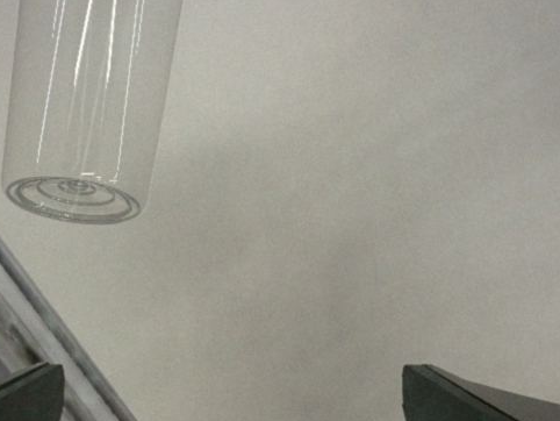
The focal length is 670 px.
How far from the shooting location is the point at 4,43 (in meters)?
0.283

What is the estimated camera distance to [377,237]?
11.81 inches

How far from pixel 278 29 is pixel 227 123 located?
0.044m

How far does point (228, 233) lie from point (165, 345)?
6.5 centimetres

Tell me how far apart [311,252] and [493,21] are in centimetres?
12.0

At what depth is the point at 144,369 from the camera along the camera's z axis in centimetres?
32.2

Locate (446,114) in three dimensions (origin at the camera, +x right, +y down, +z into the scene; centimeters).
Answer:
(6.9, -3.9, 28.4)

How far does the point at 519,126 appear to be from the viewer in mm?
285

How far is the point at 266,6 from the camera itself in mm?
276

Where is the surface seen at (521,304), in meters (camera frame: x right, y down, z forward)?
(0.107, 0.042, 0.306)

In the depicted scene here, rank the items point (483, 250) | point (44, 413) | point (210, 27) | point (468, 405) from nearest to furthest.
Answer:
point (468, 405)
point (44, 413)
point (210, 27)
point (483, 250)

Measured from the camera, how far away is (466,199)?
0.294 m

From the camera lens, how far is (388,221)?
29.8 centimetres

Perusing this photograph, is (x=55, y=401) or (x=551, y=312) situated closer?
(x=55, y=401)

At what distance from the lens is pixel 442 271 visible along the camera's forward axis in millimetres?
303

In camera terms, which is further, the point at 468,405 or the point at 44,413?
the point at 44,413

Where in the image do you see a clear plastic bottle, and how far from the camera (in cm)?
[74, 43], 22.5 cm

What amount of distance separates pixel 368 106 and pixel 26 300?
19.6 cm
